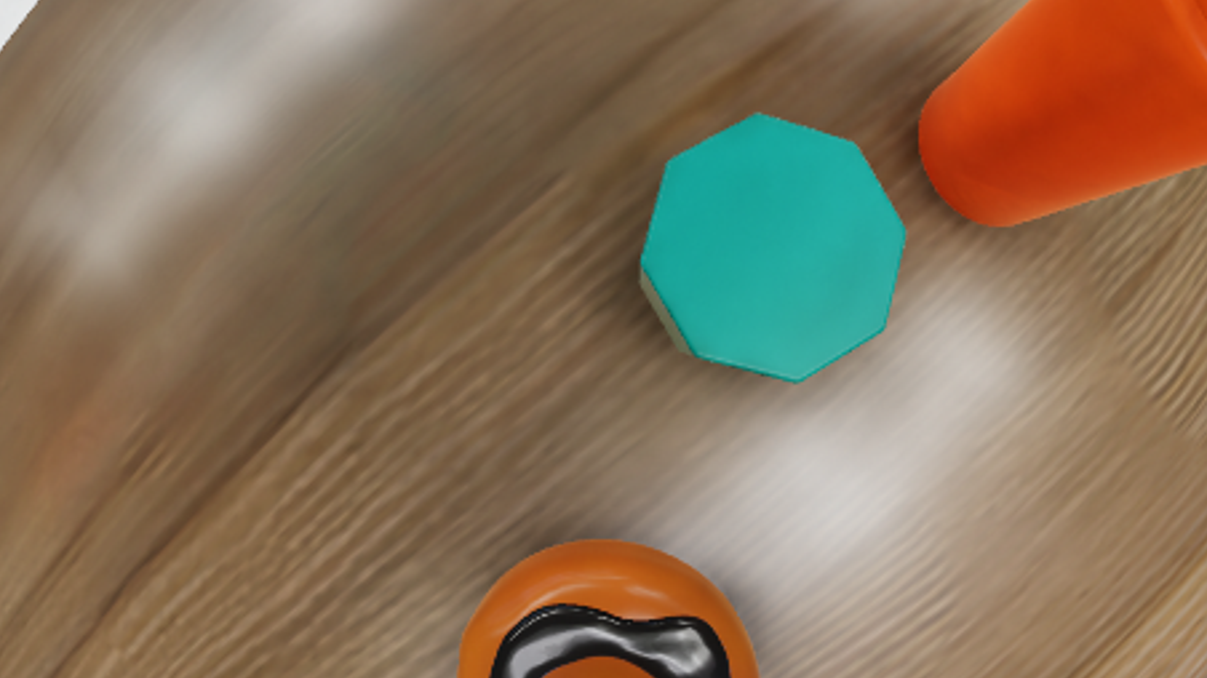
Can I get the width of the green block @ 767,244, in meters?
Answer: approximately 0.037m
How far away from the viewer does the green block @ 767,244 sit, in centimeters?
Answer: approximately 9.6cm
